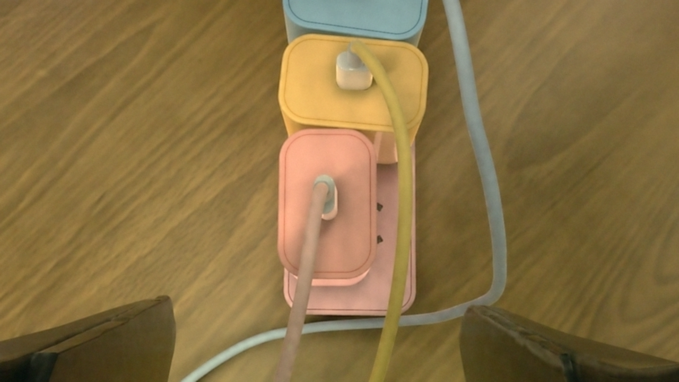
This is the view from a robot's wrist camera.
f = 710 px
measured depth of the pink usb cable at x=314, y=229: 16 centimeters
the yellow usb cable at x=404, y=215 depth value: 15 centimeters
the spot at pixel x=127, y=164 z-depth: 28 centimeters
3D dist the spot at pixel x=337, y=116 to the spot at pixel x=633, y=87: 14 centimeters
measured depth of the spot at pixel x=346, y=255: 20 centimeters
